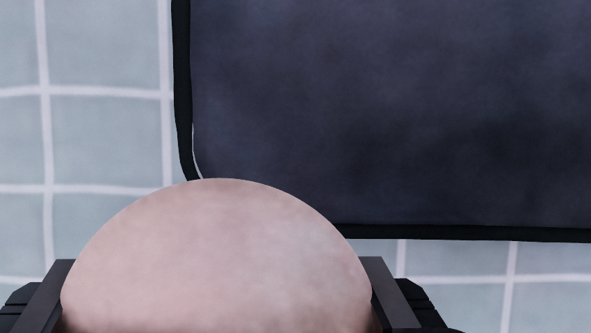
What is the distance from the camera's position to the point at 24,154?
0.279 metres

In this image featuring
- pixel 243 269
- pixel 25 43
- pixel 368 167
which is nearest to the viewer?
pixel 243 269

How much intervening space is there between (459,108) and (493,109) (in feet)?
0.043

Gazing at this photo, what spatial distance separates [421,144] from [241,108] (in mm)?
71

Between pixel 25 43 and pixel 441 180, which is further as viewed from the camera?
pixel 441 180

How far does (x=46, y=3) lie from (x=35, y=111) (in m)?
0.040

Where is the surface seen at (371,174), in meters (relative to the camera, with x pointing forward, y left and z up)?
(0.291, -0.030, -0.003)

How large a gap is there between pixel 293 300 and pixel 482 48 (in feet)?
0.629

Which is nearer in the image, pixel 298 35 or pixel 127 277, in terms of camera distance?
pixel 127 277

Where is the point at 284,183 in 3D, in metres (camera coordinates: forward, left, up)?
(0.289, 0.004, -0.007)

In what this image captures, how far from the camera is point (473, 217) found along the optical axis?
0.300 metres

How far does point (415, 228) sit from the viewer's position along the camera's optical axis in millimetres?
299

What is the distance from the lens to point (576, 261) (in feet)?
1.021

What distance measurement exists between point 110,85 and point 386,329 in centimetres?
18.3

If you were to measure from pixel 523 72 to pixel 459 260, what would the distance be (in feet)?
0.260

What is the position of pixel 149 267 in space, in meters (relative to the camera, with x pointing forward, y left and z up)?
(0.118, 0.023, -0.016)

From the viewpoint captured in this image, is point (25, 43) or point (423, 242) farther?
point (423, 242)

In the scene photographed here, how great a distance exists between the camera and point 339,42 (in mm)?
278

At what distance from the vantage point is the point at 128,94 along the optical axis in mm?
276

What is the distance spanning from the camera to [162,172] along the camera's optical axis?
283mm

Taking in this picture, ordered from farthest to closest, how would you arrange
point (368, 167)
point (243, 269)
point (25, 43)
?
point (368, 167) > point (25, 43) > point (243, 269)

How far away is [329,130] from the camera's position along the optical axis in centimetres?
28.5

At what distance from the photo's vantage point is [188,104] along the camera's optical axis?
277 mm
